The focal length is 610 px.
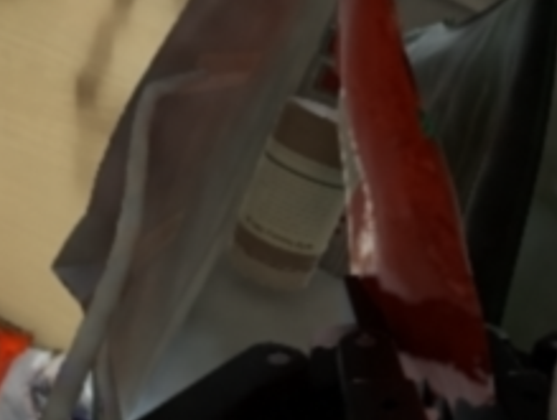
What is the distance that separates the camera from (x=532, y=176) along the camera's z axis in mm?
132

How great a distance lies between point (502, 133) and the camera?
14.7cm

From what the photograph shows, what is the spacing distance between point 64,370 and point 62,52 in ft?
1.284

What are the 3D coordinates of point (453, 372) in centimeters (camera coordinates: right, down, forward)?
(3.4, 3.2, 11.2)

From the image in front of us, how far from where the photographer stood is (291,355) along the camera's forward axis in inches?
4.62

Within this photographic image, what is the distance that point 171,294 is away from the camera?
253 mm

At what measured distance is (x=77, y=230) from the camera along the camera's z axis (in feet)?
0.501

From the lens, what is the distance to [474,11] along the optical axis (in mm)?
364

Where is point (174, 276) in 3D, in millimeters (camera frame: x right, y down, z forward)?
(-43, 27, 248)

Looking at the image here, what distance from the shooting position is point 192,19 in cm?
13.8

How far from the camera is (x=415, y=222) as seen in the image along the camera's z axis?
0.360ft

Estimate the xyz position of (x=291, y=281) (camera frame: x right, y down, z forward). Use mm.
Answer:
(7, 42, 359)

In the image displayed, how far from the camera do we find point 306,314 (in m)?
0.359
